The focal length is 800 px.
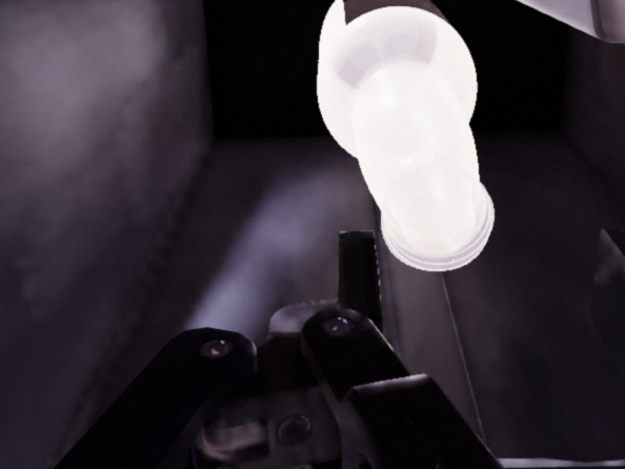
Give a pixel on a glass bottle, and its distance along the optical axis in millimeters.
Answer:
(404, 118), 217 millimeters

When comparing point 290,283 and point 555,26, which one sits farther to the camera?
point 555,26

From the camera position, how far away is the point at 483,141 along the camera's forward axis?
0.410m

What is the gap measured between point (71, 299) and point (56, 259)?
1.5cm

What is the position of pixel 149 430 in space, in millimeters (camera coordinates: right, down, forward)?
(-20, 25, 100)

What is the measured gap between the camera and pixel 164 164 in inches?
12.68

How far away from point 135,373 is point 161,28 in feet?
0.480

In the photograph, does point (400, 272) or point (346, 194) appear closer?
point (400, 272)

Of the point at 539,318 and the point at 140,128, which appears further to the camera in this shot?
the point at 140,128

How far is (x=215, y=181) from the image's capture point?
0.374 m

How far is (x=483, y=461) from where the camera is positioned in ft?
0.287

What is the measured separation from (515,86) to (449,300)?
0.182 meters

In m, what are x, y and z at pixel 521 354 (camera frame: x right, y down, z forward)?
(0.063, 0.037, 0.242)

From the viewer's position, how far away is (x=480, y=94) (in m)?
0.414

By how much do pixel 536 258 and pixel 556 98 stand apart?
0.149 metres

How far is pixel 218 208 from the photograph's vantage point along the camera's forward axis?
0.346 metres

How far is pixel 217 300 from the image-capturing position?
277 millimetres

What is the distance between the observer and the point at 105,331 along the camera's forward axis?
9.73 inches
